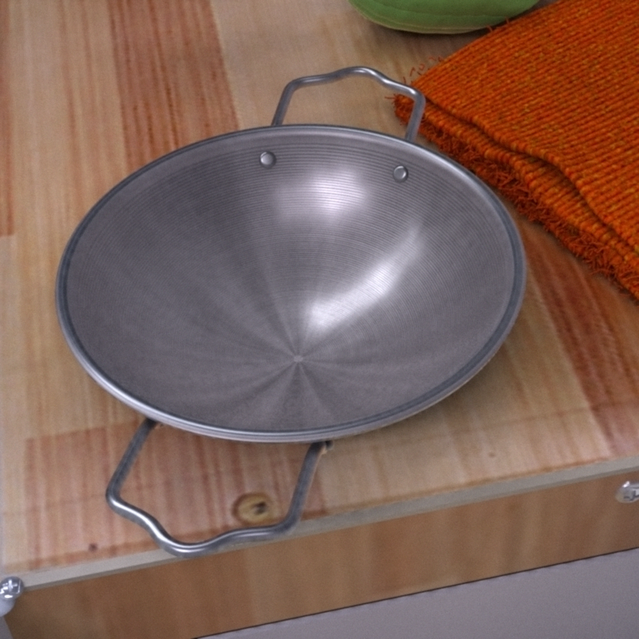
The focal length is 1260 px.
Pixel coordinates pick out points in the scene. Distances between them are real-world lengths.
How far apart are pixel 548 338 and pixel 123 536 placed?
0.357 feet

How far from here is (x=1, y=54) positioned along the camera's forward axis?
385 millimetres

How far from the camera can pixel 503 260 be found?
273mm

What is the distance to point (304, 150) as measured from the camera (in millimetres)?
307

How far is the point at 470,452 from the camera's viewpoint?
10.80 inches

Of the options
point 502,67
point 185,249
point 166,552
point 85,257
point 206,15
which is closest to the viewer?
point 166,552

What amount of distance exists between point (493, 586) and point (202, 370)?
0.277 ft

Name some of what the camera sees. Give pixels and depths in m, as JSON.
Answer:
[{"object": "silver metal container", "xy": [352, 284], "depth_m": 0.303}]

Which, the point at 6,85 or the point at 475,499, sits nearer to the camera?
the point at 475,499

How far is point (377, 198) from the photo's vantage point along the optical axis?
304mm

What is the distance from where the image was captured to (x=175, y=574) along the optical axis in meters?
0.263

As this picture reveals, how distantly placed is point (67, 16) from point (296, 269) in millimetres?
144

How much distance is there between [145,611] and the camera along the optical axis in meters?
0.271

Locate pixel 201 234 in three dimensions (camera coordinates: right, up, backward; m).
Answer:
(-0.029, 0.020, -0.304)

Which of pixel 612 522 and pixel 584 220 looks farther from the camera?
pixel 584 220

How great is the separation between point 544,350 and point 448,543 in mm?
52

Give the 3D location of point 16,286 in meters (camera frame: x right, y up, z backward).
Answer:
(-0.076, 0.008, -0.315)

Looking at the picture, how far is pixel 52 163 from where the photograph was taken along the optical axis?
0.348m
